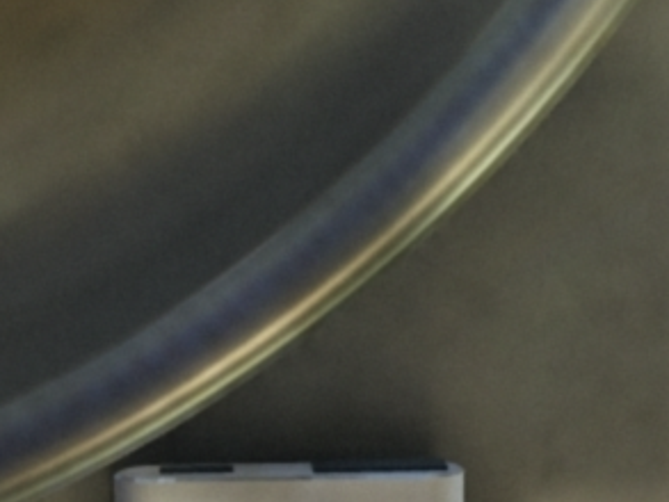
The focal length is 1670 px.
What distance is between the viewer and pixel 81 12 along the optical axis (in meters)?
0.164

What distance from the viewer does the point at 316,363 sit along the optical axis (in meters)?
0.184

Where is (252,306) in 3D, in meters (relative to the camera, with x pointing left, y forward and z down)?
(0.005, 0.107, 0.004)

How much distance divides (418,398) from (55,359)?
0.252ft

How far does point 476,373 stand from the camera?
0.185 m

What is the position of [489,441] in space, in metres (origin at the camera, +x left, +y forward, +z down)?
(-0.017, 0.186, 0.021)

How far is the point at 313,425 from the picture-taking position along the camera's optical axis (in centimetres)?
18.4

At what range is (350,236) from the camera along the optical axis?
107mm

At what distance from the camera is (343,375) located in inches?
7.25

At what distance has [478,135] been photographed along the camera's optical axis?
0.351 feet

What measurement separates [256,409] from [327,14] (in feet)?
0.189

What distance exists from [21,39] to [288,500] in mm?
55

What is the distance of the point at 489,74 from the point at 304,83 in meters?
0.030

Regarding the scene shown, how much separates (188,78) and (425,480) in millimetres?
53

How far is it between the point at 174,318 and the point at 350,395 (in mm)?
78

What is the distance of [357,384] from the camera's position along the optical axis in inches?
7.26

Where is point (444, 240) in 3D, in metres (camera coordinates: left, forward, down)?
(-0.012, 0.184, -0.001)

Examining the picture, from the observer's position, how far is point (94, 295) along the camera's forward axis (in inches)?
4.87
